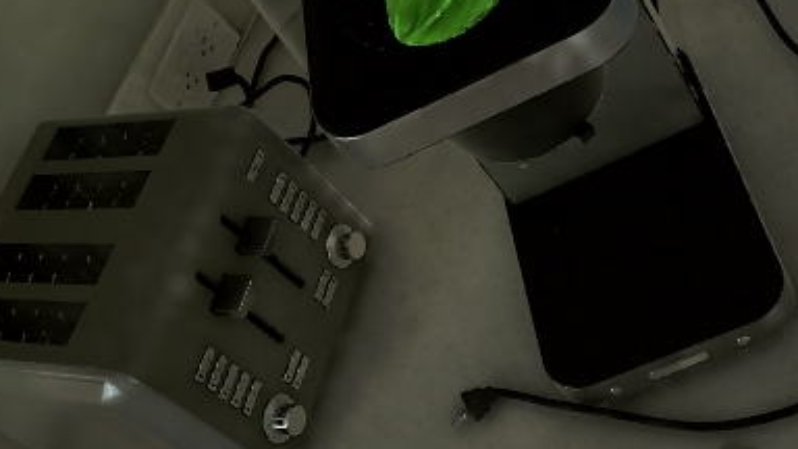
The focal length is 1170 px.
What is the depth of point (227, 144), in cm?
87.3
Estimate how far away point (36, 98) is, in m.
1.077
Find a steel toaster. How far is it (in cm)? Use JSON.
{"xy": [94, 325], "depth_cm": 81.4}
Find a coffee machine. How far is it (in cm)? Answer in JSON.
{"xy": [651, 188], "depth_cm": 85.4}
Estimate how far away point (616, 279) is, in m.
0.822
